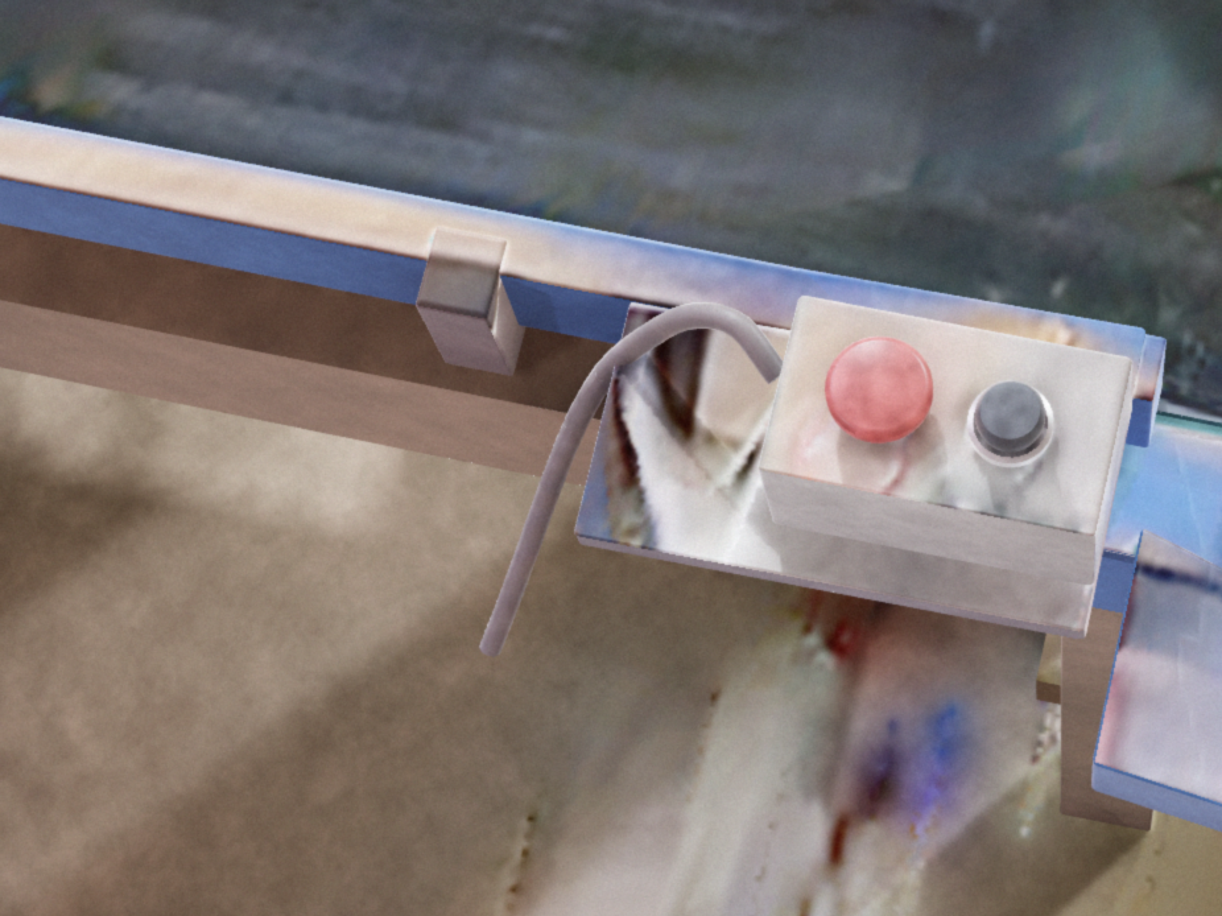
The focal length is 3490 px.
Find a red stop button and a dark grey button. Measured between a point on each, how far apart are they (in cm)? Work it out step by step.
Red stop button: at (875, 374), depth: about 125.1 cm
Dark grey button: at (1012, 419), depth: about 124.1 cm
Offset in the image plane: about 5.1 cm
Depth offset = 125.1 - 124.1 = 1.0 cm
Total distance = sqrt(offset in the image plane^2 + depth offset^2) = sqrt(5.1^2 + 1.0^2) = 5.2 cm
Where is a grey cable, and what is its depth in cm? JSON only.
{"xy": [722, 316], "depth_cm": 131.0}
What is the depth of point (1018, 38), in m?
1.442
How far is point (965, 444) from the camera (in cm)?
126.1
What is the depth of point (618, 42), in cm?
146.1
